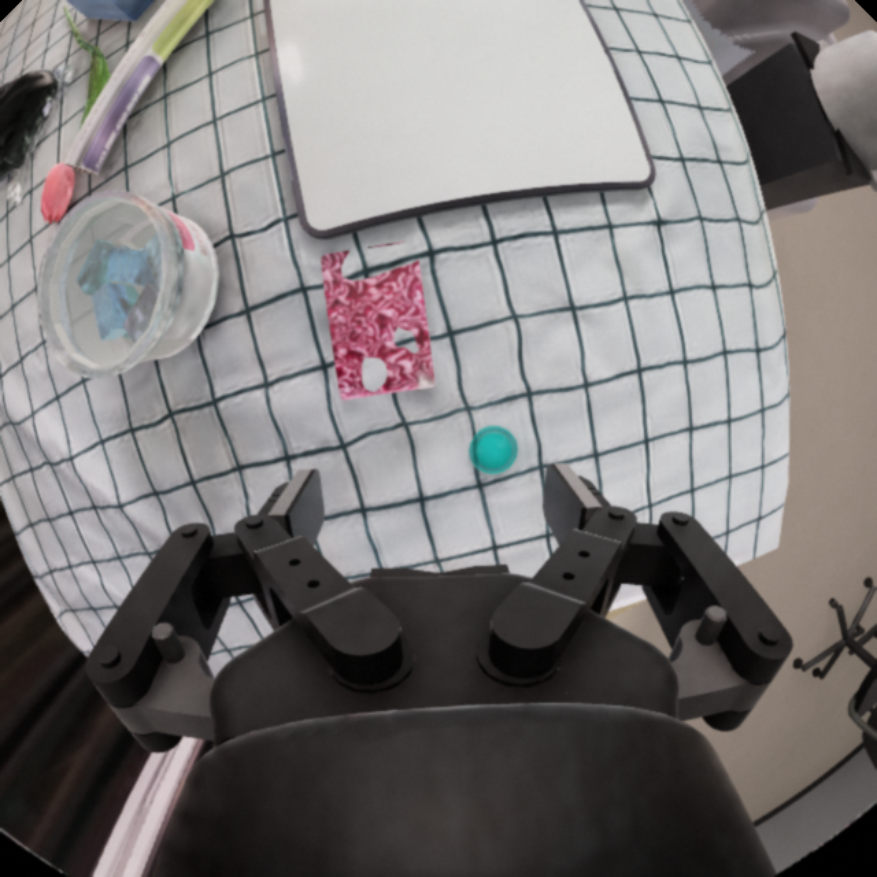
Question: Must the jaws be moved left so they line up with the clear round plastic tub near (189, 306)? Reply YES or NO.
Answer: YES

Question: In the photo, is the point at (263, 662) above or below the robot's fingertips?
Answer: Below

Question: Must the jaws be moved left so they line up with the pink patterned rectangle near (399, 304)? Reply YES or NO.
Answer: YES

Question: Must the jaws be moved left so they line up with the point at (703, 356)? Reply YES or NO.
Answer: NO

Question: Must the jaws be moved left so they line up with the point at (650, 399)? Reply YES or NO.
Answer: NO

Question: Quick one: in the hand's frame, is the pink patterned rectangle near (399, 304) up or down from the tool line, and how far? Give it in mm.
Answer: 65 mm up

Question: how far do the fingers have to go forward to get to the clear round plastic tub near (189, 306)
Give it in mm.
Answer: About 70 mm

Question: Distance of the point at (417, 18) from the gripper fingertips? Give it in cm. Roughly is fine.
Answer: About 29 cm

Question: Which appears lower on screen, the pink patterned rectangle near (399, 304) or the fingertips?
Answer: The fingertips

